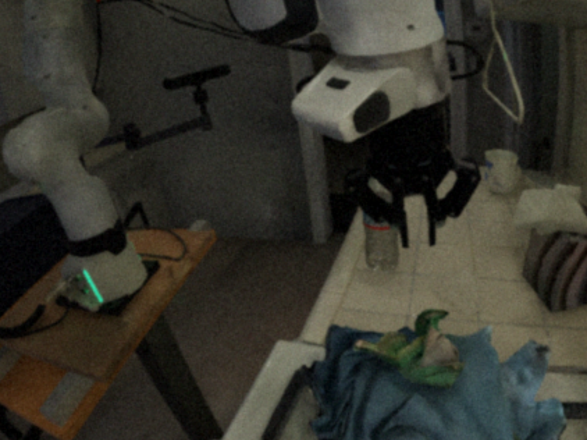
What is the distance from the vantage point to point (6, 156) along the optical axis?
448mm

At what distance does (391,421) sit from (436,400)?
58 millimetres

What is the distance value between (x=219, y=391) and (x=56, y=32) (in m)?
1.51

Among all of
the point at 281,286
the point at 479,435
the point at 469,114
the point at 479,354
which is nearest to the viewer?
the point at 479,435

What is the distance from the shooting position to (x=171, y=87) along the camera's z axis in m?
0.77

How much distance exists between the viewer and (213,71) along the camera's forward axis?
2.716ft

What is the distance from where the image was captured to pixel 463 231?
717 mm

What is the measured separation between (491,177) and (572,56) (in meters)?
0.50

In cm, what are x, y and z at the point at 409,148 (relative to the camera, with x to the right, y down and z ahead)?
(9.1, -5.7, 27.5)

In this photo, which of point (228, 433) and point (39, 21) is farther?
point (39, 21)

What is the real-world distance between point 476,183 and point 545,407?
27.0 centimetres

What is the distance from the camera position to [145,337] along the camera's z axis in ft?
2.38

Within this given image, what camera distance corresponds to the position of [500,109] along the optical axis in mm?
1736

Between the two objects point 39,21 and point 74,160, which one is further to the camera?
point 74,160

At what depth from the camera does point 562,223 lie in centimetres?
41.9

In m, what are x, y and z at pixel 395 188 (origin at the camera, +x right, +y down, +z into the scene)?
(0.095, -0.030, 0.330)

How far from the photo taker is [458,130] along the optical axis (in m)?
1.87
